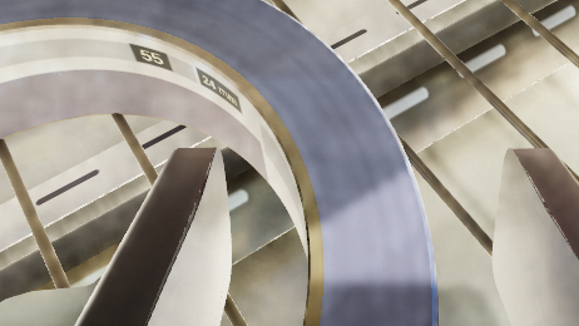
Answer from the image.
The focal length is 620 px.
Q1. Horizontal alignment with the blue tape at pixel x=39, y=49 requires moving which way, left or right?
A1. left

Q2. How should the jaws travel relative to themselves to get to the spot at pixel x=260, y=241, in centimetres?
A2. 2.0 centimeters to the left, 3.3 centimeters down, 3.6 centimeters forward

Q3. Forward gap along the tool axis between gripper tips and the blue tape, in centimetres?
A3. 1.7 centimeters

